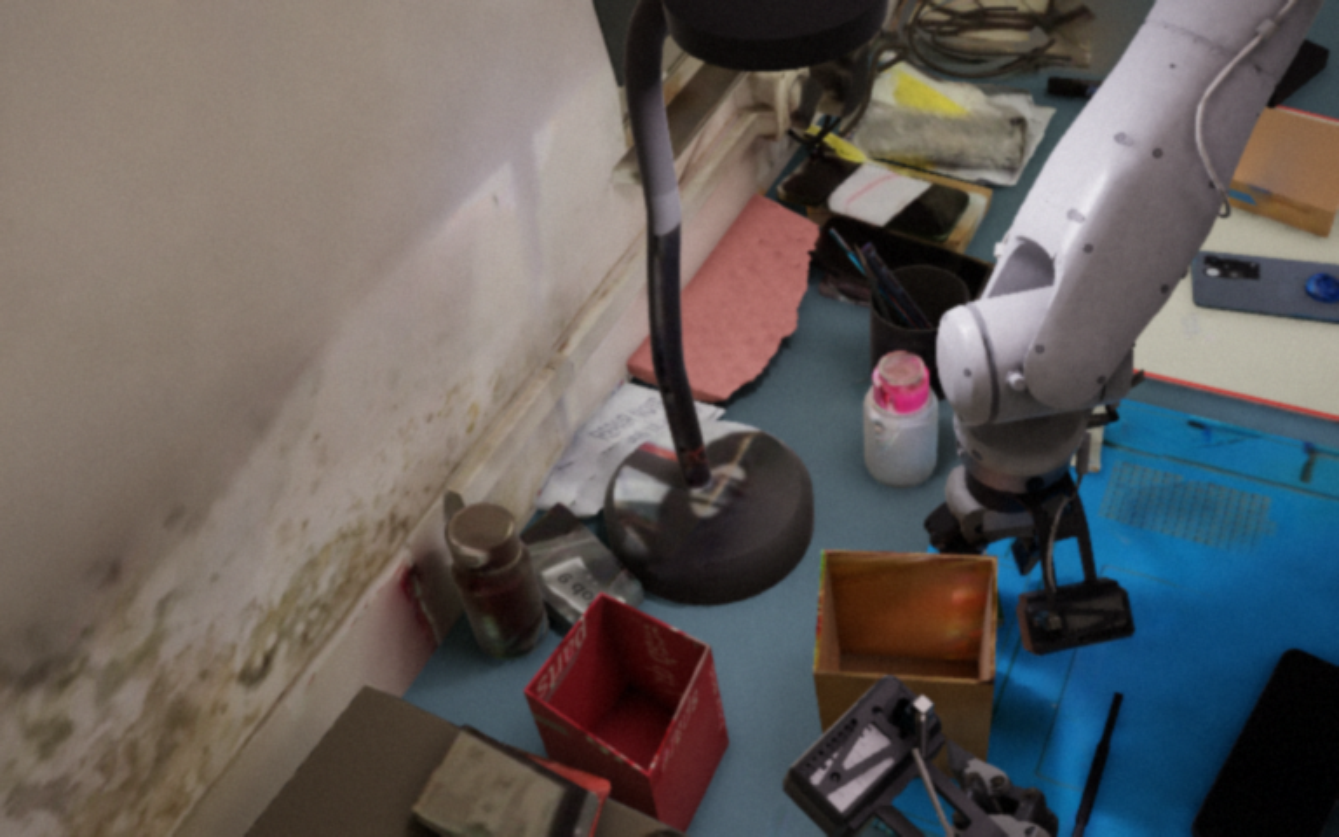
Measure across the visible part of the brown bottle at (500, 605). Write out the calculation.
Physical size ≈ 5.7 cm
Opposite edges: (467, 616), (540, 594)
Apparent size = √((540 − 467)² + (616 − 594)²) = 76 px
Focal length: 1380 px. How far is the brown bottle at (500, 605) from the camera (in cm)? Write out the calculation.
Distance from the camera = focal length × physical size ÷ apparent size = 1380 × 5.7 ÷ 76 = 103.5 cm
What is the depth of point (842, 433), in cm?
119.1
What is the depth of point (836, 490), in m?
1.15
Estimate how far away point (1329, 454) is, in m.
1.11
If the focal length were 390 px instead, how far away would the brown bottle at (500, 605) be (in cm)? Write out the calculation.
Distance from the camera = focal length × physical size ÷ apparent size = 390 × 5.7 ÷ 76 = 29.2 cm
